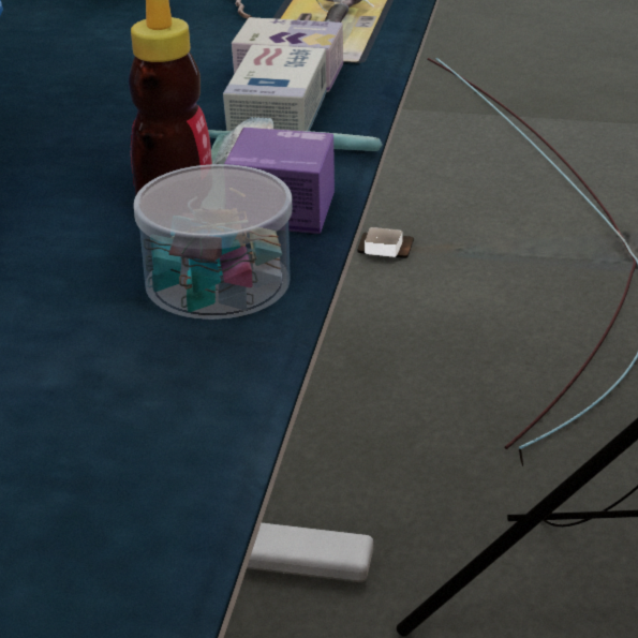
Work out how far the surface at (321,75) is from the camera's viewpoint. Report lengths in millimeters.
1162 mm.
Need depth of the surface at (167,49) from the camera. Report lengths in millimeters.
950 mm.
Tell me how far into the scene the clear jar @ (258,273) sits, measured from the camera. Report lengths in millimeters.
884 mm.
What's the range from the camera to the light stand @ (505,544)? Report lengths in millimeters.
1621 mm.
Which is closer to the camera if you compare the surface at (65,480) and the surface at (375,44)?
The surface at (65,480).
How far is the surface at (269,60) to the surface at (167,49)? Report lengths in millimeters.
214 mm.
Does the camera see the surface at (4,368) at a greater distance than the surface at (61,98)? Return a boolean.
False
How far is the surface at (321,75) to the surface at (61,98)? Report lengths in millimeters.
227 mm.
